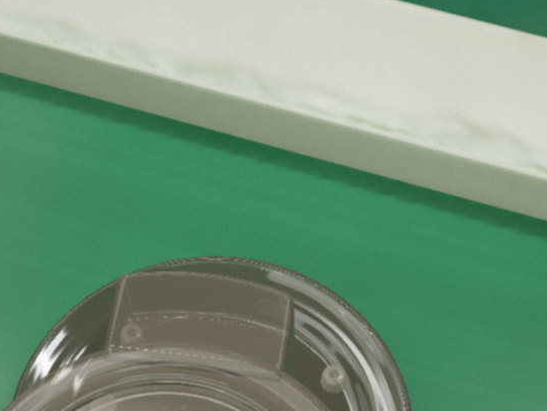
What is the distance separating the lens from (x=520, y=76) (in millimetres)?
520

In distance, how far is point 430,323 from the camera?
1.658 feet

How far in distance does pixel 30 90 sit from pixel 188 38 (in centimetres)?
4.5

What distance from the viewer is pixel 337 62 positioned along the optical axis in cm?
52.3

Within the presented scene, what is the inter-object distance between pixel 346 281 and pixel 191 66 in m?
0.065

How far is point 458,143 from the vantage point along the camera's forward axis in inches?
20.09

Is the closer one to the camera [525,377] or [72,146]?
[525,377]

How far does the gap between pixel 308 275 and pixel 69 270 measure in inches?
2.26

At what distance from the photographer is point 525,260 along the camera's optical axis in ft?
1.686

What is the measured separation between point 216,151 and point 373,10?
0.052 metres

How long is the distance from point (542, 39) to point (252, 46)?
71mm

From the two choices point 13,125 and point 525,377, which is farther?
point 13,125

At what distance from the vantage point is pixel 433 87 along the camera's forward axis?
0.519 meters

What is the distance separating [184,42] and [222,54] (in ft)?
0.033

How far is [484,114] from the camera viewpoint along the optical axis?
514mm

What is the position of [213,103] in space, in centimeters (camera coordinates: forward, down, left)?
(52.5, -2.5, 1.5)

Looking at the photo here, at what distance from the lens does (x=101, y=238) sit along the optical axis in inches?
20.45

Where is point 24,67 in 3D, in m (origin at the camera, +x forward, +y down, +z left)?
(0.540, -0.035, 0.062)

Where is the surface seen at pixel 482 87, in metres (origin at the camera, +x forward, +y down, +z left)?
(0.518, -0.028, -0.050)

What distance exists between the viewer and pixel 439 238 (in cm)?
51.7
